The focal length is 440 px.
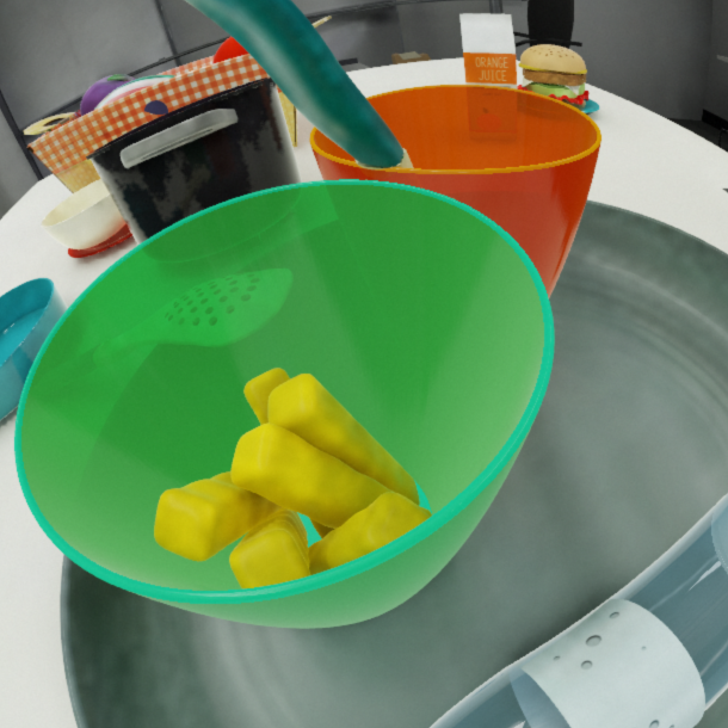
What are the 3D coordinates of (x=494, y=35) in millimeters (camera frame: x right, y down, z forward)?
(102, -249, 262)

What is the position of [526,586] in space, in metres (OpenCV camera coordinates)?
(0.042, 0.055, 0.097)

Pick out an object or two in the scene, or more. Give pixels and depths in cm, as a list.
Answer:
- juice carton (493, 55): 26.8 cm
- toy fry (265, 454): 7.2 cm

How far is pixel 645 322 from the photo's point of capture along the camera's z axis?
15.4 cm

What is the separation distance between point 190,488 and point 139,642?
5.9 centimetres

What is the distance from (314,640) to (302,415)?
0.06 meters

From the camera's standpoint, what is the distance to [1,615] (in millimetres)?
107

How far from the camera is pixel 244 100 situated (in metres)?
0.19

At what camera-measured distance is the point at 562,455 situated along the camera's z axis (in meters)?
0.12

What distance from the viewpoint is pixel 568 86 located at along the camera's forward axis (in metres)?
0.34

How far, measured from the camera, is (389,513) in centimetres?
6.3

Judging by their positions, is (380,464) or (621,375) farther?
(621,375)

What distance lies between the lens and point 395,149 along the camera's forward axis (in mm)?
79

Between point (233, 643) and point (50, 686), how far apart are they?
7.4 cm

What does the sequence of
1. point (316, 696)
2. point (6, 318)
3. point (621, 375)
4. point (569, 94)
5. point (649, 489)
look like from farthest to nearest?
1. point (569, 94)
2. point (6, 318)
3. point (621, 375)
4. point (649, 489)
5. point (316, 696)

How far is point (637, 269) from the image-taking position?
6.40 inches

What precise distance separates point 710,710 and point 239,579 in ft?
0.39

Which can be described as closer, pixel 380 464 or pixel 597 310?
pixel 380 464
